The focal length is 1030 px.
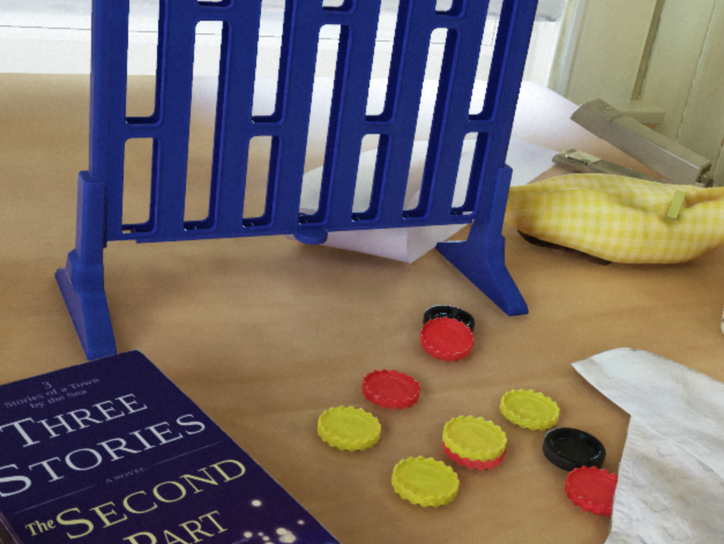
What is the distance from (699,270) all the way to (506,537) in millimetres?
374

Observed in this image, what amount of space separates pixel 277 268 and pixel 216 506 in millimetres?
279

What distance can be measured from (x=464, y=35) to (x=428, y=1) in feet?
0.107

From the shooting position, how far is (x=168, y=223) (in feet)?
1.885

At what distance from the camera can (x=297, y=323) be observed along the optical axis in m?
0.610

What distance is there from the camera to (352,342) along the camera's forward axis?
1.967 feet

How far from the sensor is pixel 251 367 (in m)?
0.560

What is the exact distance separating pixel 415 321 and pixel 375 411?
0.107 metres

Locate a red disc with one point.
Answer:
(402,396)

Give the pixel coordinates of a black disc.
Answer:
[565,451]

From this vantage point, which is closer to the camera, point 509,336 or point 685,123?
point 509,336

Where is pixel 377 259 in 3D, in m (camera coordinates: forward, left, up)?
(0.707, -0.010, 0.009)

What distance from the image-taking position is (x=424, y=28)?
0.586m

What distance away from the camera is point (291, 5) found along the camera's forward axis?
56.0 centimetres

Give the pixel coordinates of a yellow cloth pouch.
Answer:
(640, 225)

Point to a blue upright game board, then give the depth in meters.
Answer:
(461, 60), 0.606 meters

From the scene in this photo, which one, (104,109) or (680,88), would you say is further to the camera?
(680,88)

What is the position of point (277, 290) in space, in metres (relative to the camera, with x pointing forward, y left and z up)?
(0.645, 0.053, -0.012)

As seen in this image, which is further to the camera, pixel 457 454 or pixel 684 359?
pixel 684 359

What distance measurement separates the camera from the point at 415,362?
23.19 inches

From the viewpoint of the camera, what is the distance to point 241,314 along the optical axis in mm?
612

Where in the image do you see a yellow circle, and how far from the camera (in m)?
(348, 427), 0.514 m
